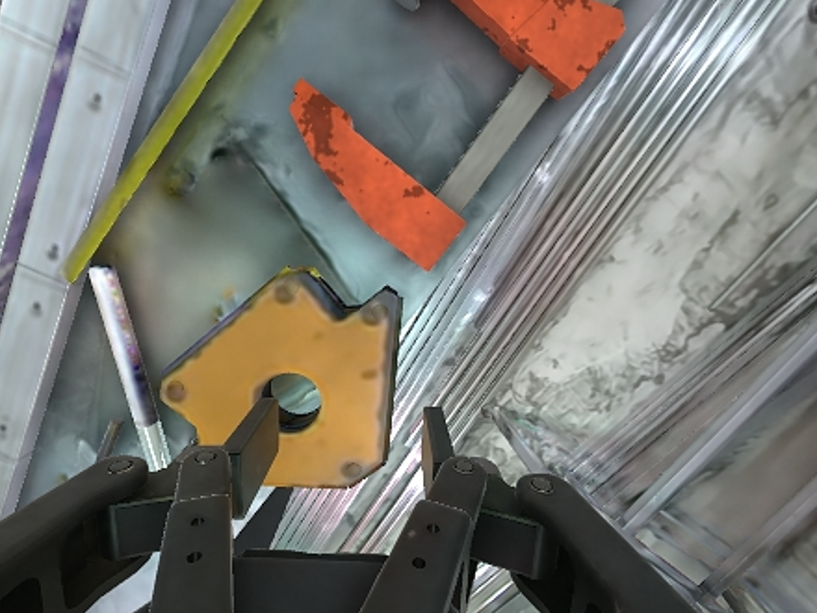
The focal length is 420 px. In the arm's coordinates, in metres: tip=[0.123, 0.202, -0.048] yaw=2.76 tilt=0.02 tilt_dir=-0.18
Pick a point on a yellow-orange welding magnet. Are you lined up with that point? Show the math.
Yellow-orange welding magnet: pixel (348, 368)
Where the gripper would land: (361, 383)
Offset right in the picture ≈ -0.006 m
Offset up in the picture ≈ 0.007 m
Picture right, in the arm's axes = (cos(yaw), sin(yaw)) = (cos(2.76), sin(2.76)) = (-0.928, 0.372)
Picture up, in the arm's axes = (-sin(yaw), cos(yaw)) = (-0.372, -0.928)
Move = offset right × picture right + offset up × picture up = -0.006 × (-0.928, 0.372) + 0.007 × (-0.372, -0.928) = (0.003, -0.009) m
New position = tip + move = (0.123, 0.202) + (0.003, -0.009) = (0.126, 0.193) m
Length of the move = √(0.003² + (-0.009)²) = 0.009 m
Lined up (within 0.02 m)? 0.009 < 0.02, so yes
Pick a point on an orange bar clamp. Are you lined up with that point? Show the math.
Orange bar clamp: pixel (556, 17)
Where the gripper would land: (361, 383)
Offset right in the picture ≈ 0.071 m
Offset up in the picture ≈ 0.154 m
Picture right, in the arm's axes = (cos(yaw), sin(yaw)) = (cos(2.76), sin(2.76)) = (-0.928, 0.372)
Picture up, in the arm's axes = (-sin(yaw), cos(yaw)) = (-0.372, -0.928)
Move = offset right × picture right + offset up × picture up = 0.071 × (-0.928, 0.372) + 0.154 × (-0.372, -0.928) = (-0.123, -0.117) m
New position = tip + move = (0.123, 0.202) + (-0.123, -0.117) = (0.000, 0.085) m
Length of the move = √((-0.123)² + (-0.117)²) = 0.170 m
Lined up (within 0.02 m)? 0.170 ≥ 0.02, so no
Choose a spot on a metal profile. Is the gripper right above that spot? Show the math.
Metal profile: pixel (73, 164)
Where the gripper would land: (361, 383)
Offset right in the picture ≈ -0.130 m
Offset up in the picture ≈ 0.093 m
Picture right, in the arm's axes = (cos(yaw), sin(yaw)) = (cos(2.76), sin(2.76)) = (-0.928, 0.372)
Picture up, in the arm's axes = (-sin(yaw), cos(yaw)) = (-0.372, -0.928)
Move = offset right × picture right + offset up × picture up = -0.130 × (-0.928, 0.372) + 0.093 × (-0.372, -0.928) = (0.086, -0.135) m
New position = tip + move = (0.123, 0.202) + (0.086, -0.135) = (0.209, 0.067) m
Length of the move = √(0.086² + (-0.135)²) = 0.160 m
Lined up (within 0.02 m)? 0.160 ≥ 0.02, so no
